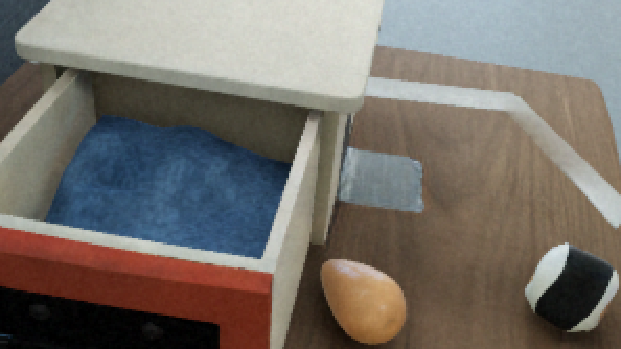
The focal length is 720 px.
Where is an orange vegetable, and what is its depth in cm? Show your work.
Location: (369, 310)
Edges: (337, 321), (385, 273)
Apparent size = √((385 − 337)² + (321 − 273)²) = 68 px
Actual size ≈ 2.9 cm
Depth = focal length × actual size ÷ apparent size = 720 × 2.9 ÷ 68 = 30.7 cm
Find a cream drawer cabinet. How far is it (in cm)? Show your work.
Location: (212, 15)
Edges: (35, 14), (361, 105)
Apparent size = √((361 − 35)² + (105 − 14)²) = 338 px
Actual size ≈ 15.2 cm
Depth = focal length × actual size ÷ apparent size = 720 × 15.2 ÷ 338 = 32.4 cm
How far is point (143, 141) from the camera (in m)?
0.329
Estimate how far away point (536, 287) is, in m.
0.347
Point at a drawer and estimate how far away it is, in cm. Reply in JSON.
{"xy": [95, 320], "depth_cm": 24.9}
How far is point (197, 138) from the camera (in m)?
0.335
